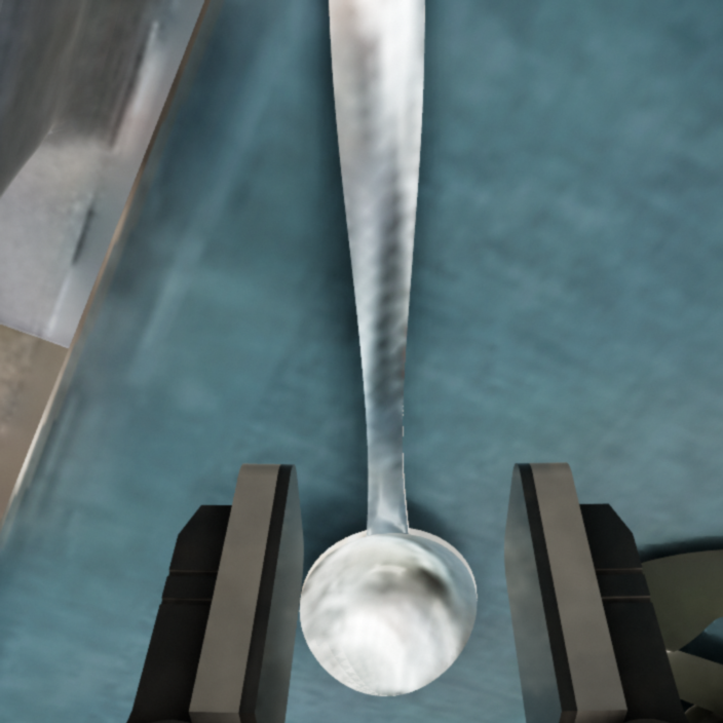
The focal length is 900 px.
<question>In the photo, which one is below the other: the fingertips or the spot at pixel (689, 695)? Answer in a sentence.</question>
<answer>The spot at pixel (689, 695) appears below the fingertips in the photo.</answer>
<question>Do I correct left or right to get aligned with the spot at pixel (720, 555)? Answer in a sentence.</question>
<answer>Relative to the end effector, the spot at pixel (720, 555) falls on the right.</answer>
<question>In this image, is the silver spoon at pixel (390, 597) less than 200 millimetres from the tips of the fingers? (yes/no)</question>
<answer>yes</answer>
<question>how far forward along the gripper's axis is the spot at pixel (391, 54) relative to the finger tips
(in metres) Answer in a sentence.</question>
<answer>Counting only the direction the gripper points, the spot at pixel (391, 54) is ahead of the jaw tips by 0.046 metres.</answer>
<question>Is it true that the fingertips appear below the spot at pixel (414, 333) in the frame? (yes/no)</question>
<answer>Yes.</answer>
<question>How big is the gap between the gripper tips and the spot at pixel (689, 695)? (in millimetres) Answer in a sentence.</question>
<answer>The spot at pixel (689, 695) lies roughly 142 millimetres from the fingertips.</answer>
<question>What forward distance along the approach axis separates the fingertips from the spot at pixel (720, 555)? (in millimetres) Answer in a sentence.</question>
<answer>In the pointing direction, the distance still to close between the jaws and the spot at pixel (720, 555) is 47 millimetres.</answer>
